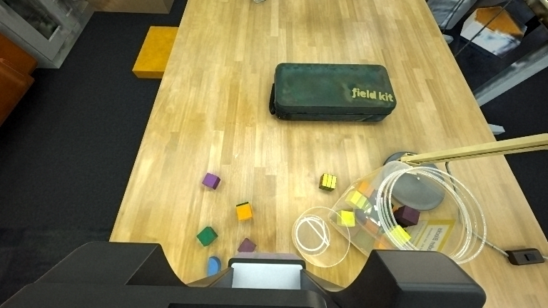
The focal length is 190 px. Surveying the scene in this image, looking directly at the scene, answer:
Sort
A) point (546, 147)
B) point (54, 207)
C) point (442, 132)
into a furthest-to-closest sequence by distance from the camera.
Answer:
point (54, 207)
point (442, 132)
point (546, 147)

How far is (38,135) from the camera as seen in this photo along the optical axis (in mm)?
1231

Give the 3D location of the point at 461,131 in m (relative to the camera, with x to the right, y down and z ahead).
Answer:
(0.495, -0.059, 0.492)

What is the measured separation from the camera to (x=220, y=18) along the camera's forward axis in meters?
0.648

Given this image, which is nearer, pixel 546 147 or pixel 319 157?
pixel 546 147

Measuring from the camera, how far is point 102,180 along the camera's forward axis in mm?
1126

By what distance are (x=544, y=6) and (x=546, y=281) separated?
2.677 feet

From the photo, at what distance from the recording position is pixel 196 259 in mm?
365

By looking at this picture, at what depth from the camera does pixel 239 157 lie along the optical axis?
45.0 cm

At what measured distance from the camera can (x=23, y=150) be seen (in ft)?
3.900

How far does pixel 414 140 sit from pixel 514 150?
0.200 metres

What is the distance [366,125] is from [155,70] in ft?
5.015

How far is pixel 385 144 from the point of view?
472 mm

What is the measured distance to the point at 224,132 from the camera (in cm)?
47.5

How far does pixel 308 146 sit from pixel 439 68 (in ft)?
1.668

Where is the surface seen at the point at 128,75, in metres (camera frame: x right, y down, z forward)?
(-1.136, -0.614, 1.448)

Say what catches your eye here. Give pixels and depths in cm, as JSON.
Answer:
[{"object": "small green cube", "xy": [208, 233], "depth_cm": 35.9}, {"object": "lamp cable switch", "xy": [513, 255], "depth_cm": 36.6}, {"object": "dark green case", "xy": [294, 86], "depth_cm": 44.9}, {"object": "plum block", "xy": [407, 212], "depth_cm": 33.1}, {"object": "desk lamp", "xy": [531, 142], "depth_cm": 26.1}]

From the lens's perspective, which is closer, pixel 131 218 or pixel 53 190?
pixel 131 218
